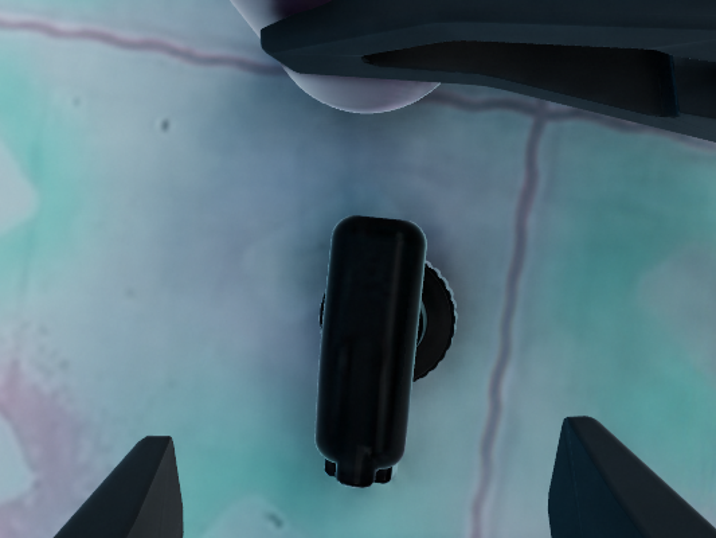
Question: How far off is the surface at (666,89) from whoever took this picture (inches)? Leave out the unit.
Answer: 5.6

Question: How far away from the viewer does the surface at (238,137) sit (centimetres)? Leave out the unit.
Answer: 21.5

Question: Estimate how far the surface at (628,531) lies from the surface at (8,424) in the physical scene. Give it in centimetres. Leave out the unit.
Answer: 17.9

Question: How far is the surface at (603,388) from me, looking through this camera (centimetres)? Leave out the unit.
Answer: 20.0

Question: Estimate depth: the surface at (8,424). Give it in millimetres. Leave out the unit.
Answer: 217

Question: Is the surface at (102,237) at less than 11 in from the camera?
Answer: yes

